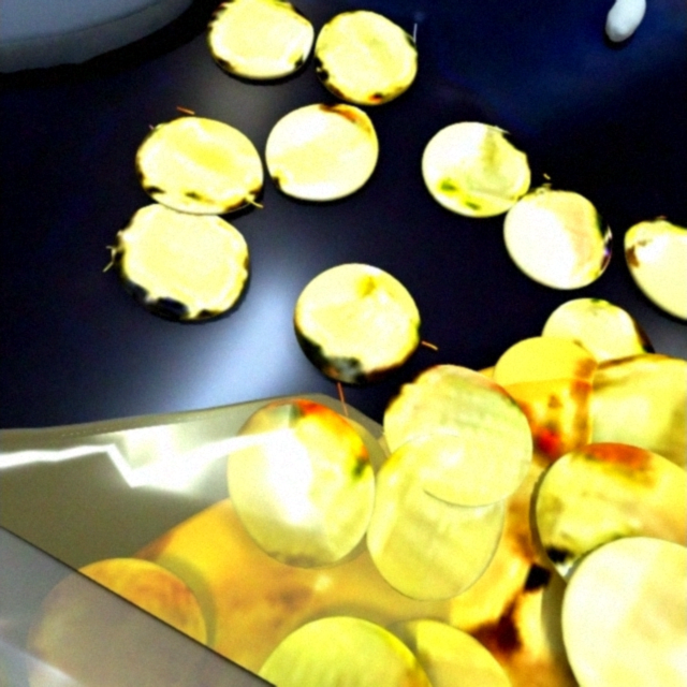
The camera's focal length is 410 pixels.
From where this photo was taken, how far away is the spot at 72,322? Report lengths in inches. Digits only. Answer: 4.1
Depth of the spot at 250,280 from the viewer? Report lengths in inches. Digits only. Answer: 4.4
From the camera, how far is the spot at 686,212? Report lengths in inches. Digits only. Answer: 5.1
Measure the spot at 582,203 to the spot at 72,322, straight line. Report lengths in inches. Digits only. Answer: 5.7
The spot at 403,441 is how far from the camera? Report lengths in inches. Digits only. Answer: 3.4
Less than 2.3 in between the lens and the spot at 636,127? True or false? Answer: false
